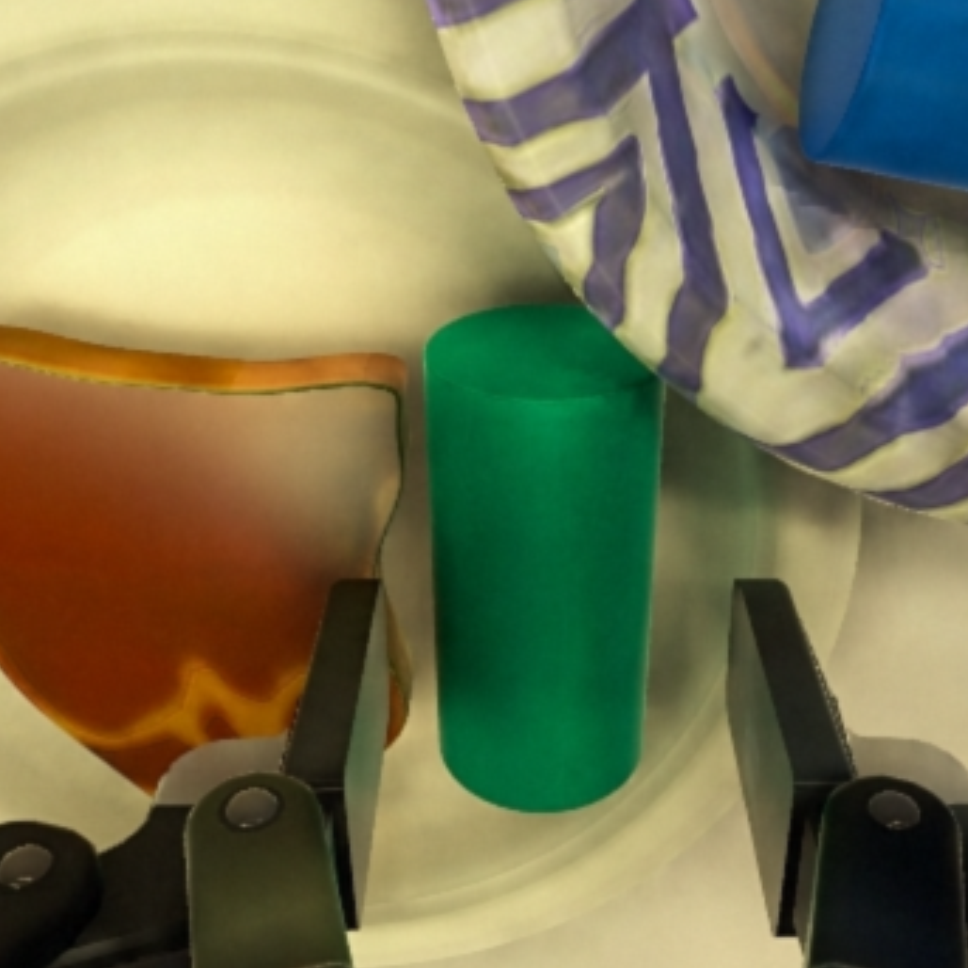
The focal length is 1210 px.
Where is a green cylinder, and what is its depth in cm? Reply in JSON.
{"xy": [526, 379], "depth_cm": 13.3}
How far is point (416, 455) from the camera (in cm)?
16.4
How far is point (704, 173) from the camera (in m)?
0.122
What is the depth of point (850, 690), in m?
0.186
